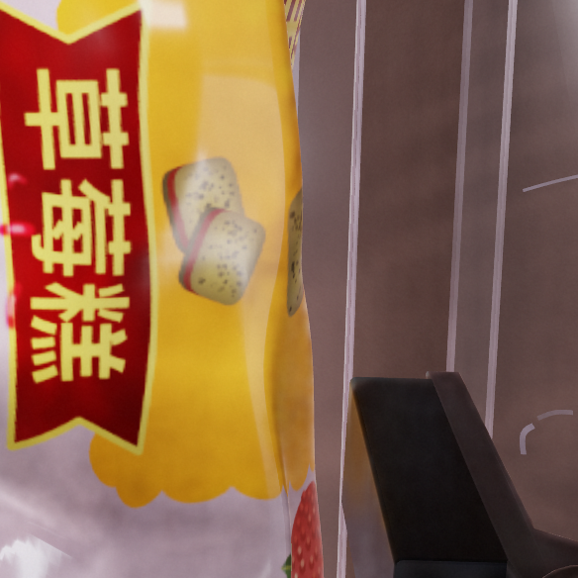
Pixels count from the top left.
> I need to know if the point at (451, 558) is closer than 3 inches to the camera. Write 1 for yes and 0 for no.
0
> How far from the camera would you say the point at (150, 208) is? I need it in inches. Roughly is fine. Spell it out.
seven inches
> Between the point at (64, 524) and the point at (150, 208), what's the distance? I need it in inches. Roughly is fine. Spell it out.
two inches
